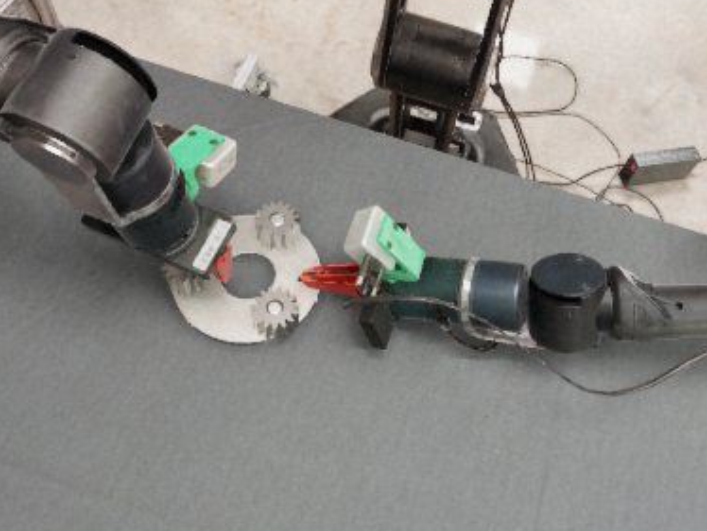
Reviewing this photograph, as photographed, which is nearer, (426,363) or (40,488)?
(40,488)

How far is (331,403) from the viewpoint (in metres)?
0.59

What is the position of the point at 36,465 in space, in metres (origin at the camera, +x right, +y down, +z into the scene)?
(-0.249, 0.158, 0.551)

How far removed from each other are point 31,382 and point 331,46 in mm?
1702

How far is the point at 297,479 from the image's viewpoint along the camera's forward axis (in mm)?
555

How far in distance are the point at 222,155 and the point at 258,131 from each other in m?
0.21

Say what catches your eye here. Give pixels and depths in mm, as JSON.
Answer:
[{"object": "gear", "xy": [282, 237], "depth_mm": 640}, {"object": "charger", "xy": [672, 165], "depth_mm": 1824}, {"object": "silver carrier plate", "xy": [208, 318], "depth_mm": 613}]

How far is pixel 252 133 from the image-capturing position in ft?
2.41

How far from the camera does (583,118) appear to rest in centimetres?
199.6

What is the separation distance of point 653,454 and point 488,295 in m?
0.22

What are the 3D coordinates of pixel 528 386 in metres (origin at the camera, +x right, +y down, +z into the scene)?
(0.162, 0.112, 0.606)

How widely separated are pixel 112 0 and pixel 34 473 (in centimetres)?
191.1

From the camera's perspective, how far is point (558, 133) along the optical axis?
6.444 ft

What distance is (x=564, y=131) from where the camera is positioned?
6.462ft

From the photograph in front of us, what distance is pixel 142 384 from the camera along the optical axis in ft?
1.93

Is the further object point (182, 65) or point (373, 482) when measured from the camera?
point (182, 65)

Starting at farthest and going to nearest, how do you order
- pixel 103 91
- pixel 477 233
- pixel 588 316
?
pixel 477 233 → pixel 588 316 → pixel 103 91

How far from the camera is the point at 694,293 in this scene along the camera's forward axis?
509 millimetres
